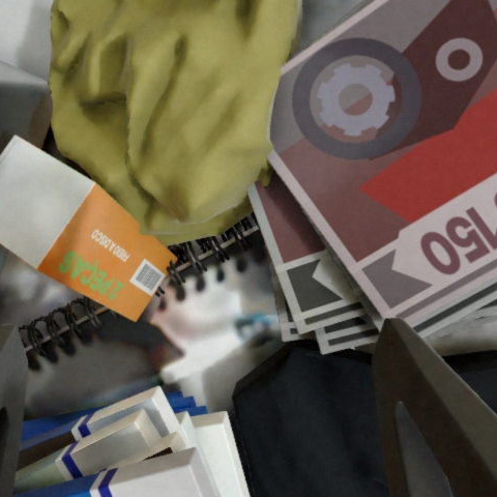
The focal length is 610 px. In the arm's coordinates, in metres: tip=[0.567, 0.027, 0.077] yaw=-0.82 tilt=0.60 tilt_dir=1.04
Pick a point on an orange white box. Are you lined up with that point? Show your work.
Orange white box: pixel (52, 231)
Where the gripper would land if lowered vertically: (264, 219)
Error right in the picture ~ -0.082 m
Error up in the picture ~ 0.000 m
Picture right, in the arm's axes = (cos(yaw), sin(yaw)) = (cos(-0.82), sin(-0.82)) = (0.682, -0.731)
Picture up, in the arm's axes = (-sin(yaw), cos(yaw)) = (0.731, 0.682)
Move = error right * picture right + error up * picture up = -0.082 * (0.682, -0.731) + 0.000 * (0.731, 0.682) = (-0.056, 0.060) m
New position = tip + move = (0.567, 0.027) + (-0.056, 0.060) = (0.511, 0.087) m
Distance to move = sqrt((-0.056)**2 + 0.060**2) = 0.082 m
Lined up (within 0.02 m)? 0.082 >= 0.02, so no
